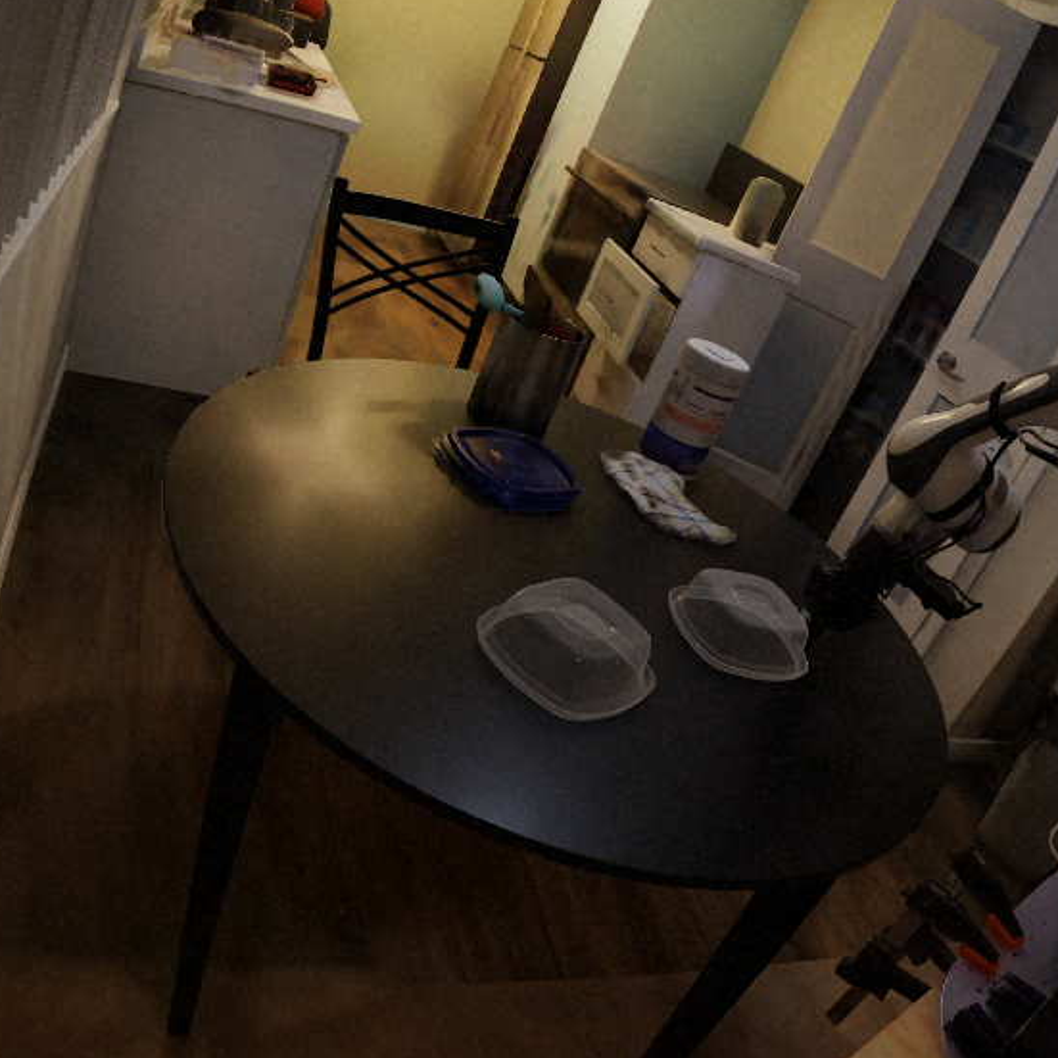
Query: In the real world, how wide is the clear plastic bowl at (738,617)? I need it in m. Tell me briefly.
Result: It measures about 0.17m.
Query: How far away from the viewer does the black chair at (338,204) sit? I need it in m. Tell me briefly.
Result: That's 1.91m.
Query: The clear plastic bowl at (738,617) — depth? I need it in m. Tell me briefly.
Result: Around 1.15m.
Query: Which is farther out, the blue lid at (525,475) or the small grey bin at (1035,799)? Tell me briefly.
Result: The small grey bin, I'd say.
